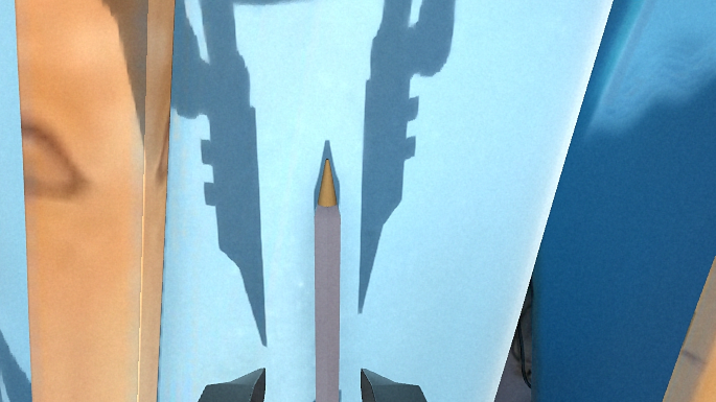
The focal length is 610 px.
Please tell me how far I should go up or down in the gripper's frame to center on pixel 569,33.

10.6 cm up

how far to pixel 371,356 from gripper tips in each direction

2.0 cm right, then 0.1 cm up, then 1.9 cm forward

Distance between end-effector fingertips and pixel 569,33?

13.3 cm

